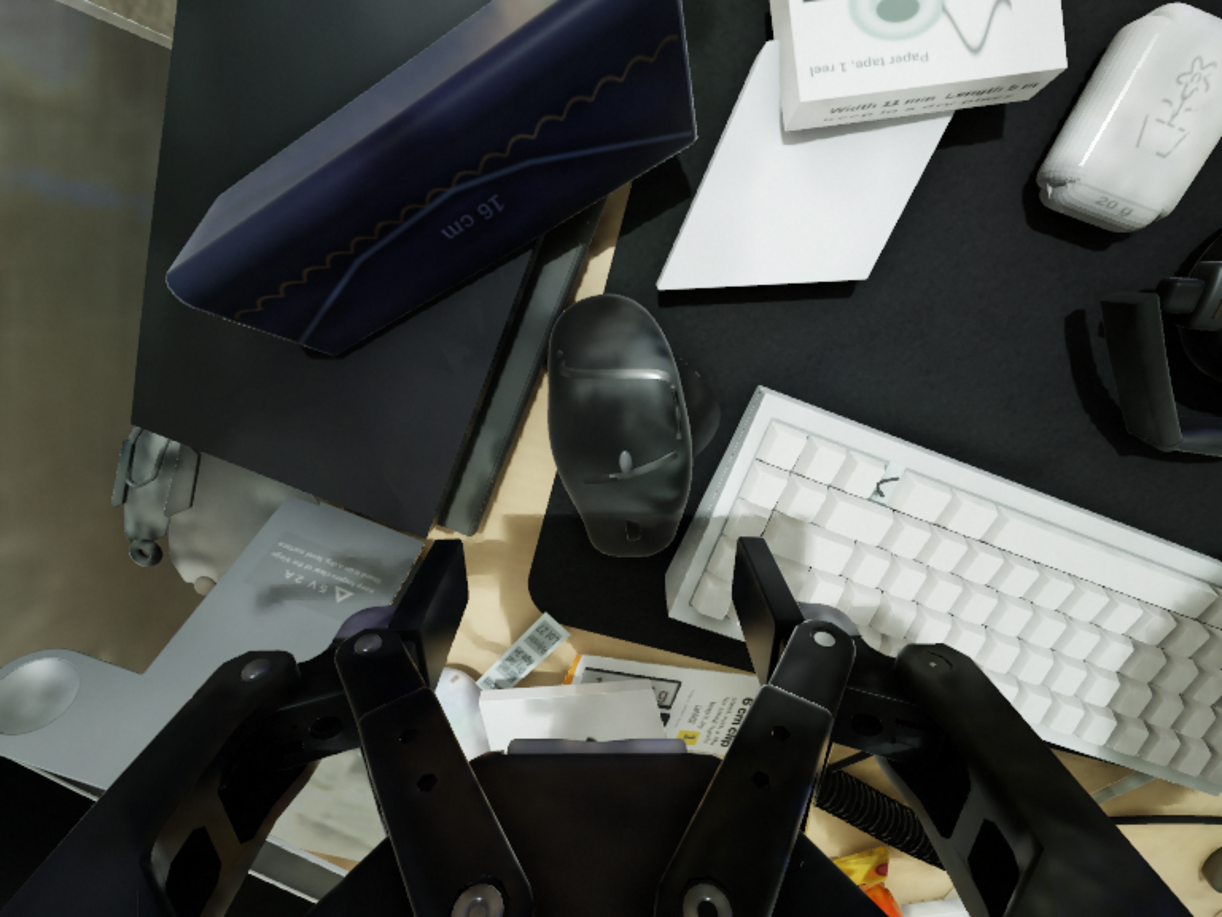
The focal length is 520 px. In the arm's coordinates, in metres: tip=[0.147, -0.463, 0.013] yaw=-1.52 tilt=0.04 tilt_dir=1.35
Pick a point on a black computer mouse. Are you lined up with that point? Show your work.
Black computer mouse: pixel (621, 475)
Spot straight below the gripper: (609, 467)
Offset right in the image ≈ 0.005 m
Offset up in the image ≈ -0.003 m
Image right, in the arm's axes = (cos(yaw), sin(yaw)) = (cos(-1.52), sin(-1.52)) = (0.051, -0.999)
Image up, in the arm's axes = (-sin(yaw), cos(yaw)) = (0.999, 0.051)
Move = offset right × image right + offset up × image up = 0.005 × (0.051, -0.999) + (-0.003) × (0.999, 0.051) = (-0.003, -0.005) m
New position = tip + move = (0.147, -0.463) + (-0.003, -0.005) = (0.144, -0.468) m
Length of the move = √((-0.003)² + (-0.005)²) = 0.006 m
Lined up (within 0.02 m)? 0.006 < 0.02, so yes
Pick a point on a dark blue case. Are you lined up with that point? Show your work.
Dark blue case: pixel (486, 142)
Spot straight below the gripper: (609, 467)
Offset right in the image ≈ -0.032 m
Offset up in the image ≈ 0.112 m
Image right, in the arm's axes = (cos(yaw), sin(yaw)) = (cos(-1.52), sin(-1.52)) = (0.051, -0.999)
Image up, in the arm's axes = (-sin(yaw), cos(yaw)) = (0.999, 0.051)
Move = offset right × image right + offset up × image up = -0.032 × (0.051, -0.999) + 0.112 × (0.999, 0.051) = (0.110, 0.038) m
New position = tip + move = (0.147, -0.463) + (0.110, 0.038) = (0.257, -0.425) m
Length of the move = √(0.110² + 0.038²) = 0.116 m
Lined up (within 0.02 m)? 0.116 ≥ 0.02, so no
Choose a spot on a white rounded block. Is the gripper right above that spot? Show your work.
White rounded block: pixel (1128, 159)
Spot straight below the gripper: (609, 467)
Offset right in the image ≈ 0.184 m
Offset up in the image ≈ 0.112 m
Image right, in the arm's axes = (cos(yaw), sin(yaw)) = (cos(-1.52), sin(-1.52)) = (0.051, -0.999)
Image up, in the arm's axes = (-sin(yaw), cos(yaw)) = (0.999, 0.051)
Move = offset right × image right + offset up × image up = 0.184 × (0.051, -0.999) + 0.112 × (0.999, 0.051) = (0.121, -0.178) m
New position = tip + move = (0.147, -0.463) + (0.121, -0.178) = (0.268, -0.641) m
Length of the move = √(0.121² + (-0.178)²) = 0.215 m
Lined up (within 0.02 m)? 0.215 ≥ 0.02, so no
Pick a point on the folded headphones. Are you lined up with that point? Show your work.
Folded headphones: pixel (1200, 333)
Spot straight below the gripper: (609, 467)
Offset right in the image ≈ 0.237 m
Offset up in the image ≈ 0.051 m
Image right, in the arm's axes = (cos(yaw), sin(yaw)) = (cos(-1.52), sin(-1.52)) = (0.051, -0.999)
Image up, in the arm's axes = (-sin(yaw), cos(yaw)) = (0.999, 0.051)
Move = offset right × image right + offset up × image up = 0.237 × (0.051, -0.999) + 0.051 × (0.999, 0.051) = (0.063, -0.234) m
New position = tip + move = (0.147, -0.463) + (0.063, -0.234) = (0.210, -0.697) m
Length of the move = √(0.063² + (-0.234)²) = 0.242 m
Lined up (within 0.02 m)? 0.242 ≥ 0.02, so no
